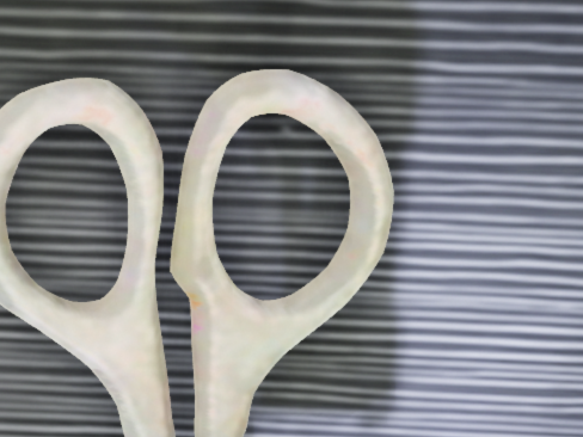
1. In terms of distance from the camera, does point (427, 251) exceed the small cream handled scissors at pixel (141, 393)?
yes
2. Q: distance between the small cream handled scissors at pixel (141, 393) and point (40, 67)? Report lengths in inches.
about 2.0 inches
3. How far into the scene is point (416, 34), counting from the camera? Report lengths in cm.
about 12.5 centimeters
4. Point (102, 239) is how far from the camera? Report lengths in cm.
about 13.1 centimeters
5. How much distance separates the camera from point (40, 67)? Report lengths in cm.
about 12.4 centimeters
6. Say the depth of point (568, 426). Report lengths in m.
about 0.142 meters
